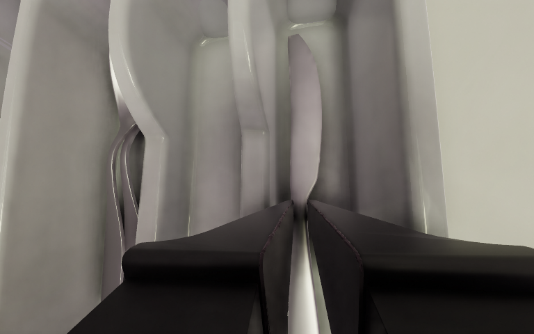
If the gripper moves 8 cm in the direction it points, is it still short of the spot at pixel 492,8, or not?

No

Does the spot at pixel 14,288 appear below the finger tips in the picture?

Yes

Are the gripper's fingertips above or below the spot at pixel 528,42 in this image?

Below

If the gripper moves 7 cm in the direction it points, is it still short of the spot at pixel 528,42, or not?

No

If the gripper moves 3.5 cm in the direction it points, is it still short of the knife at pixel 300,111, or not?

No

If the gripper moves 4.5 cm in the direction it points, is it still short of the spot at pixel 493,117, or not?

No

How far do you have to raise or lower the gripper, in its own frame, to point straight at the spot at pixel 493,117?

Up 5.2 cm

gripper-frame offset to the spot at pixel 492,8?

Right 11.1 cm, up 11.6 cm, forward 4.3 cm

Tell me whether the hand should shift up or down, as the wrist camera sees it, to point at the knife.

Up

